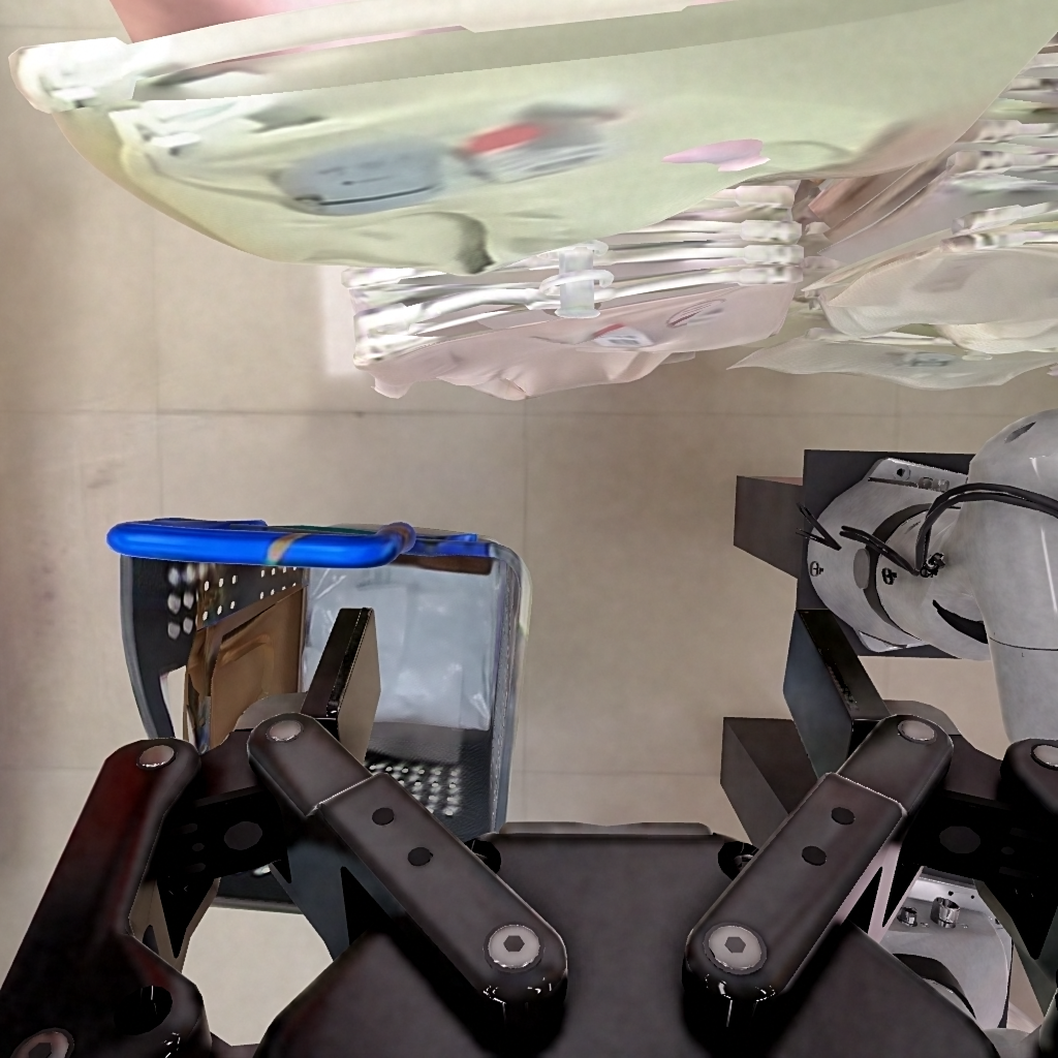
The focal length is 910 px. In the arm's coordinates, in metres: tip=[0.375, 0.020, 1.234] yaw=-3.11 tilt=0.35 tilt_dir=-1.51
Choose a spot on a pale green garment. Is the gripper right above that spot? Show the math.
Pale green garment: at (342, 154)
Where the gripper would land: (545, 467)
Offset right in the image: about -0.069 m
Offset up in the image: about 0.127 m
Image right, in the arm's axes = (cos(yaw), sin(yaw)) = (cos(-3.11), sin(-3.11)) = (-1.000, -0.032)
Image up, in the arm's axes = (-sin(yaw), cos(yaw)) = (0.032, -1.000)
Move = offset right * image right + offset up * image up = -0.069 * (-1.000, -0.032) + 0.127 * (0.032, -1.000) = (0.073, -0.125) m
New position = tip + move = (0.375, 0.020) + (0.073, -0.125) = (0.448, -0.105) m
Length of the move = sqrt(0.073^2 + (-0.125)^2) = 0.145 m
Lined up (within 0.02 m)? 0.145 >= 0.02, so no
